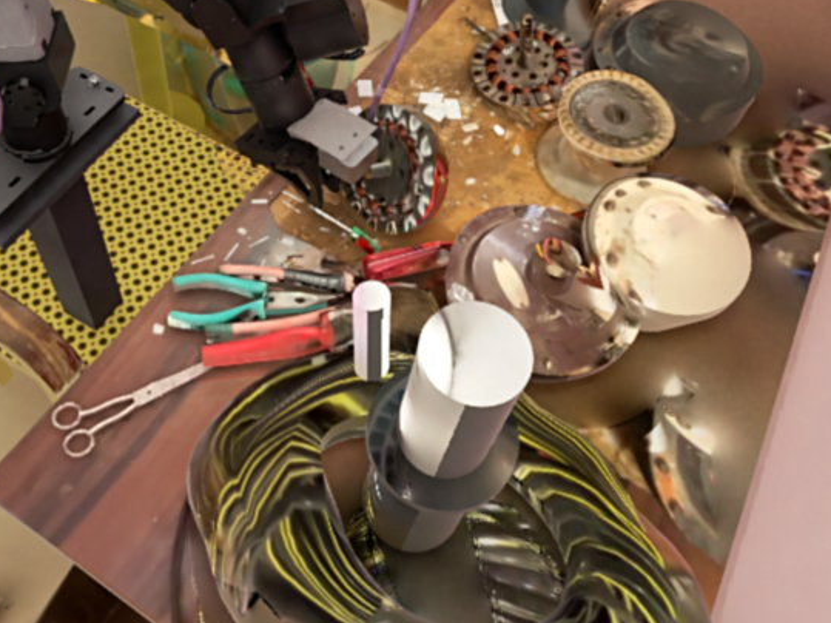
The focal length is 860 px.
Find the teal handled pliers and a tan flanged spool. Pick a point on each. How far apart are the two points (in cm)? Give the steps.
Teal handled pliers: pixel (301, 304), depth ~ 83.2 cm
Tan flanged spool: pixel (617, 124), depth ~ 89.7 cm
Difference across the image ~ 37.1 cm
Depth difference = 89.7 - 83.2 = 6.5 cm
Distance = sqrt(difference across the image**2 + depth difference**2) = sqrt(37.1**2 + 6.5**2) = 37.7 cm
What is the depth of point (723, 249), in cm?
81.3
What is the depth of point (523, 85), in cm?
100.6
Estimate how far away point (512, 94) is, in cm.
99.9
